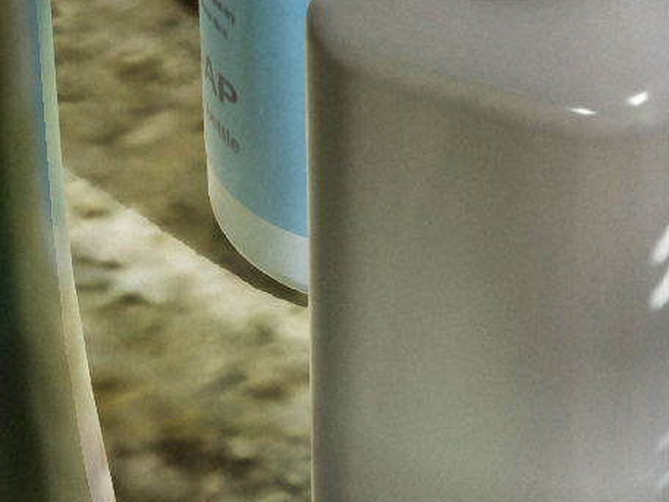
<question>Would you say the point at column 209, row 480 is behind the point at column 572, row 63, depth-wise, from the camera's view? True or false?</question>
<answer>true</answer>
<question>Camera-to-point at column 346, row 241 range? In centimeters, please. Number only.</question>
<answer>55.0</answer>
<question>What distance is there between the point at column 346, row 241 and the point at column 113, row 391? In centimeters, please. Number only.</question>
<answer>13.2</answer>
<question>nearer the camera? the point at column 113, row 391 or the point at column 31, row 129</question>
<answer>point at column 31, row 129</answer>
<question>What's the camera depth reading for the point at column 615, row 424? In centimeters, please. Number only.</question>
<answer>54.9</answer>
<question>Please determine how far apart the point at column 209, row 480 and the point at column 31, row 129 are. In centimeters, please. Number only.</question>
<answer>10.7</answer>
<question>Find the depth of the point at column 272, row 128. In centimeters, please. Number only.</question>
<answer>67.4</answer>
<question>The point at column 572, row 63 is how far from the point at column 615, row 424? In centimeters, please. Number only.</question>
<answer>5.1</answer>
